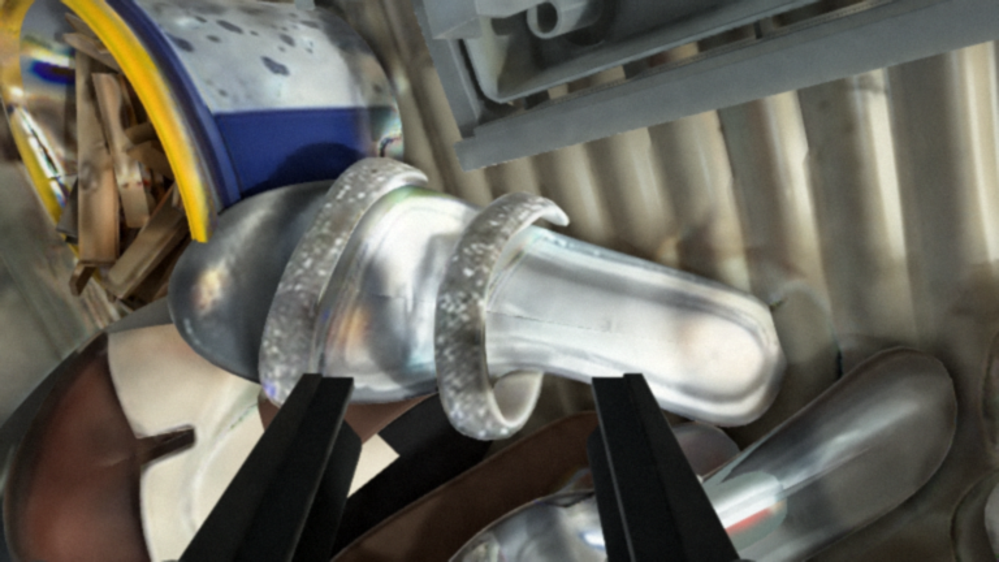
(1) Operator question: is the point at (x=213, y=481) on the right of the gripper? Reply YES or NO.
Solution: NO
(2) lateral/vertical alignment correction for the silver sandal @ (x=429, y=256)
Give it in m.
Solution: 0.020 m to the left, 0.001 m up
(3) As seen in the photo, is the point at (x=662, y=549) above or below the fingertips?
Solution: Below
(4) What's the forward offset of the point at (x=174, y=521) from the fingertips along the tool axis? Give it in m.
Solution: ~0.030 m
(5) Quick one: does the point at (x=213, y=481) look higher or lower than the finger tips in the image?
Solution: Lower
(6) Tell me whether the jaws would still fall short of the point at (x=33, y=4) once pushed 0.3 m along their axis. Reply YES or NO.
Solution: NO
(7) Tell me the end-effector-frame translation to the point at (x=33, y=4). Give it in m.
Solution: 0.176 m to the left, 0.089 m up, 0.136 m forward
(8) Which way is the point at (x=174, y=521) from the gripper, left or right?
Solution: Left
